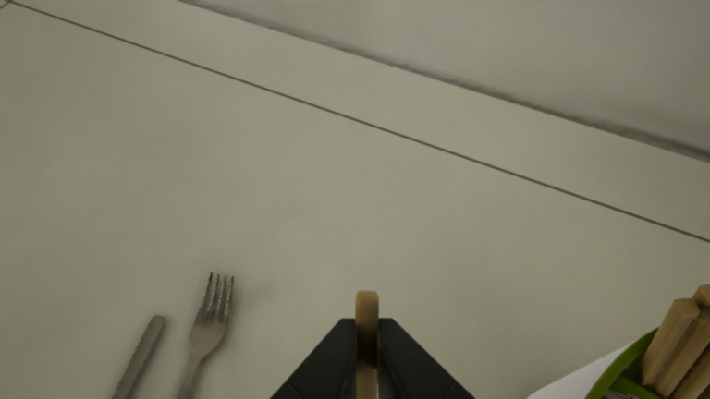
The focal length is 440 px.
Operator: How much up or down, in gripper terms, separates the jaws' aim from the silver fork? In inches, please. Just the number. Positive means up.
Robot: -4.7
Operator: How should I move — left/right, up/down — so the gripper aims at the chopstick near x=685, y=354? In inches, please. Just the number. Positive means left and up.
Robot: (-4.2, -0.9)
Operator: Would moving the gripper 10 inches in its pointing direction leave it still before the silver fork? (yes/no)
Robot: No
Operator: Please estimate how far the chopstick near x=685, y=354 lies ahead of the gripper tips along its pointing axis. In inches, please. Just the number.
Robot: 1.0
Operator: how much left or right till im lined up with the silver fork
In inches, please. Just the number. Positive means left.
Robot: 4.4
